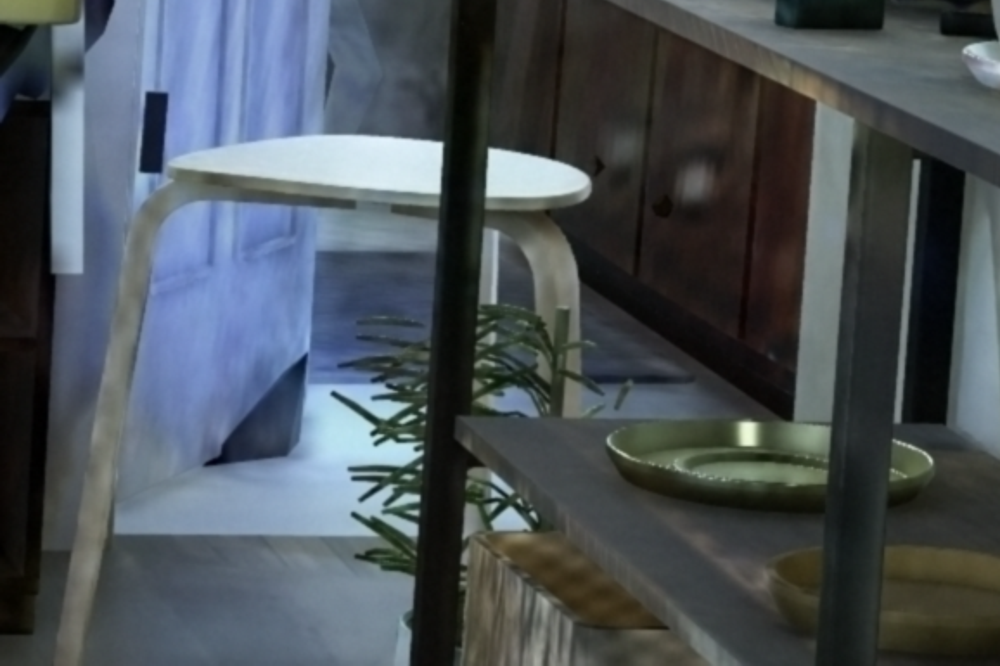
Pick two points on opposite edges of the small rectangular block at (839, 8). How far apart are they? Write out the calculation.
True span: about 5.9 cm
Endpoints: (775, 5), (883, 11)
Span in the image = sqrt((883 - 775)^2 + (11 - 5)^2) = 108 px
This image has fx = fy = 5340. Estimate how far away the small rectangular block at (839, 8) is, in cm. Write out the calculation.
Depth = focal length * true span / span in the image = 5340 * 5.9 / 108 = 291.7 cm
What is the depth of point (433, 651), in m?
3.489
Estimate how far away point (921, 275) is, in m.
3.543
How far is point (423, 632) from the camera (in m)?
3.485
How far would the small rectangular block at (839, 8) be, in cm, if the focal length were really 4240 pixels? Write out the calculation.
Depth = focal length * true span / span in the image = 4240 * 5.9 / 108 = 231.6 cm
